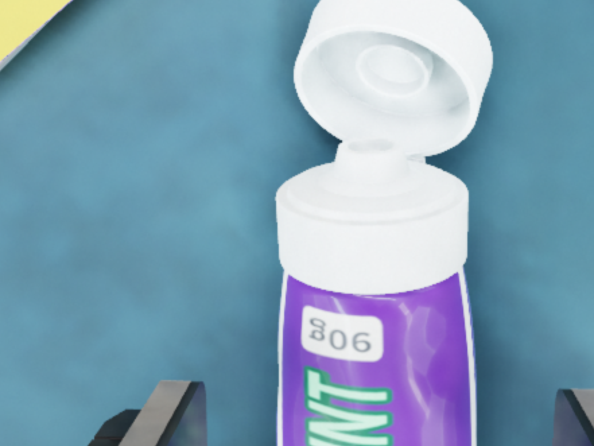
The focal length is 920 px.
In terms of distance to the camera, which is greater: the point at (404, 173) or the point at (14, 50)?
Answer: the point at (14, 50)
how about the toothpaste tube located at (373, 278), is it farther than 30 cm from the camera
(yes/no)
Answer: no
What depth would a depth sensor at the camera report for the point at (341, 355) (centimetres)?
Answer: 15.1 cm
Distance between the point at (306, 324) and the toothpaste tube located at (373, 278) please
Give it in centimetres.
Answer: 1.6 cm
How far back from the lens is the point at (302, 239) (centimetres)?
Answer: 14.7 cm
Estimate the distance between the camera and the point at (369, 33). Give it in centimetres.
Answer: 15.9 cm
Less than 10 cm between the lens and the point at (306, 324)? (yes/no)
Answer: no
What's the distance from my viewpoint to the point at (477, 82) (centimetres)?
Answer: 15.1 cm
